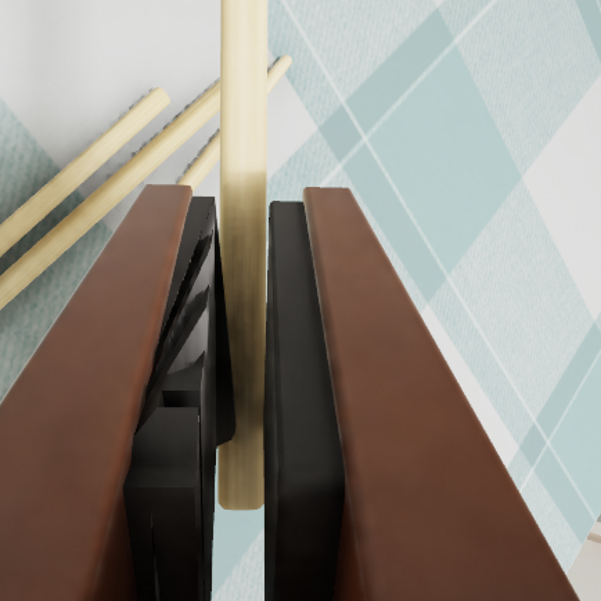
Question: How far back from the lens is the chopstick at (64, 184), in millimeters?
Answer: Roughly 157 millimeters.

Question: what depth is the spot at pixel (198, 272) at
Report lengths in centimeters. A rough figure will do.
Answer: Roughly 5 centimeters.

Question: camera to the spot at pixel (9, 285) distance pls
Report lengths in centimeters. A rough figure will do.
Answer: Roughly 15 centimeters.

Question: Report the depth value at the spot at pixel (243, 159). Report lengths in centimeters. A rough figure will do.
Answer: Roughly 7 centimeters.

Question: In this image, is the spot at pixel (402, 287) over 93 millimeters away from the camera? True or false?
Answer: False.

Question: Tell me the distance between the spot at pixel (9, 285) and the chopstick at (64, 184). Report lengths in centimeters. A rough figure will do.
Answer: Roughly 3 centimeters.

